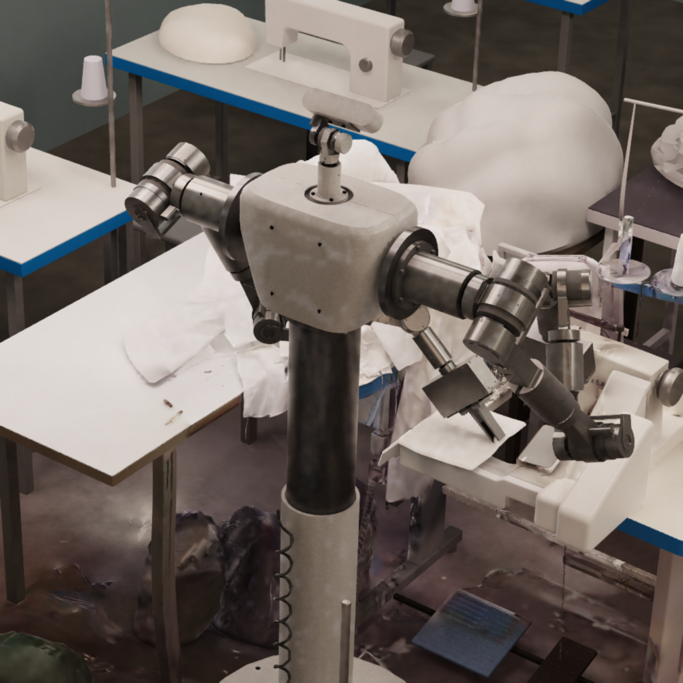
Prompt: I want to know how far the round grey knob located at (674, 382) is from the camera. Answer in m. Roughly is fine.
Response: 4.3 metres

Prompt: what depth is pixel (584, 497) at
Answer in m. Roughly is fine.
Response: 4.1 metres

Prompt: Distance of pixel (215, 284) from the lens? Answer in m. Roughly is fine.
Response: 4.9 metres

Prompt: Given pixel (571, 170) and pixel (328, 335), return the one closer to the camera.
Response: Pixel (328, 335)

Prompt: distance from camera to pixel (295, 419)? Answer in m. Roughly is fine.
Response: 4.0 metres

Prompt: Please tell me the depth of pixel (296, 589) as seen from the camera. Answer in m. Roughly is fine.
Response: 4.1 metres

Prompt: How far does the camera sit from pixel (207, 211)? Answer in m. Roughly is fine.
Response: 3.9 metres

